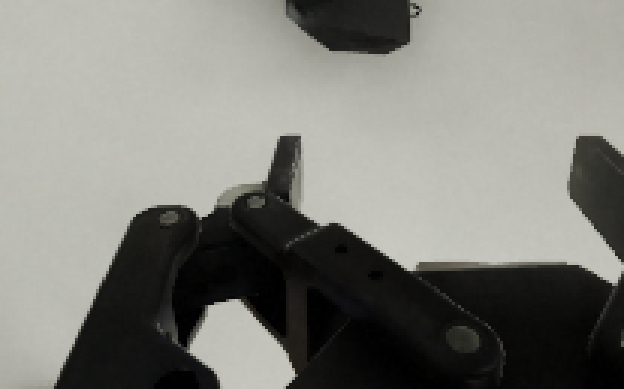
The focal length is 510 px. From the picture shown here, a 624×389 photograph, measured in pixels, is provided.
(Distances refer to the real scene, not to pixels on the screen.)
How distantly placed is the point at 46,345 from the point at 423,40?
290 millimetres

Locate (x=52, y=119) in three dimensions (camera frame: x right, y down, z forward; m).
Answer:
(-0.143, -0.045, 0.288)

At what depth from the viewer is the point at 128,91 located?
282 millimetres

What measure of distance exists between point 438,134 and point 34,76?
226mm

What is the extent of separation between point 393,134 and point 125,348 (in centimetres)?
22.6

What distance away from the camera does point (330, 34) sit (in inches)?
8.90

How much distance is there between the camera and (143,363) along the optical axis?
82 millimetres

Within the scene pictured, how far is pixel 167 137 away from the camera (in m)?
0.291

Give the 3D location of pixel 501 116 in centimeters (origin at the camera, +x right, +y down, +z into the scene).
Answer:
(11.0, -4.7, 28.4)

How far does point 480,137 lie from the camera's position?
0.289 m

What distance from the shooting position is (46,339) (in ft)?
1.113

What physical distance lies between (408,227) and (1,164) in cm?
23.6

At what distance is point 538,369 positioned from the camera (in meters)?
0.081

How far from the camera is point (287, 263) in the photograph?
0.102m

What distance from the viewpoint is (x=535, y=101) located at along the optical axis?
0.921ft

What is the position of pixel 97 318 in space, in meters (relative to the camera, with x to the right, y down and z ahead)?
(-0.034, 0.019, 0.090)
